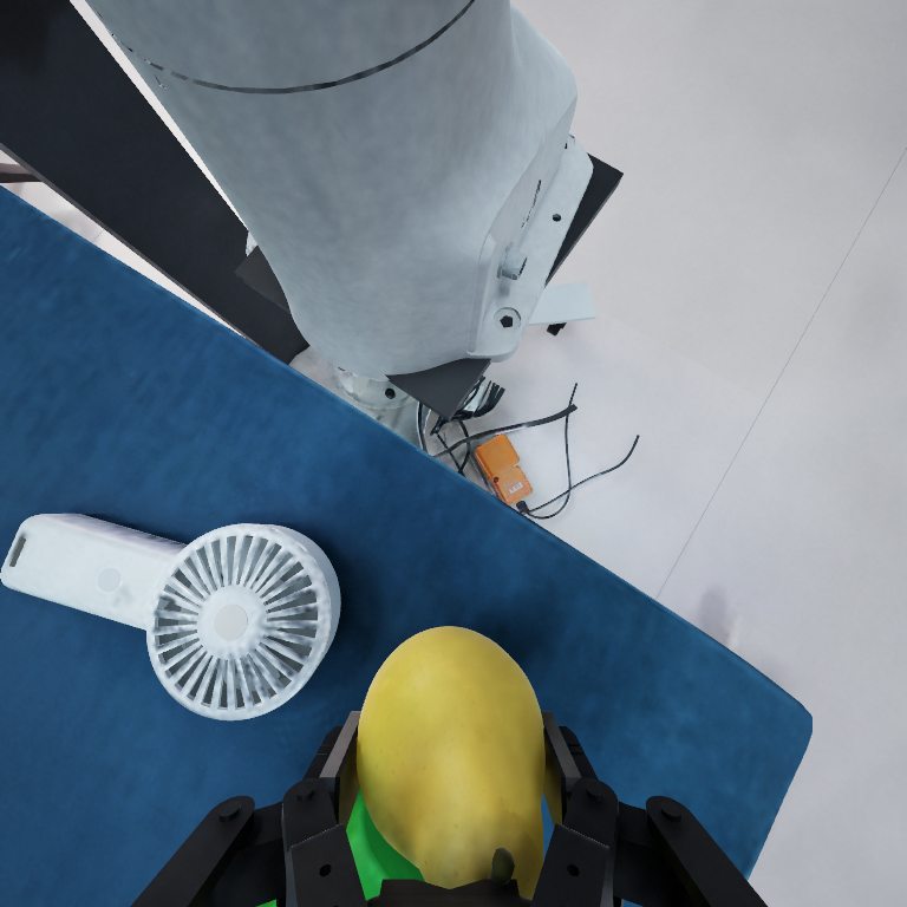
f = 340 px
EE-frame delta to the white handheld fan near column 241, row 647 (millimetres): left: 102 / up: 26 / forward: 20
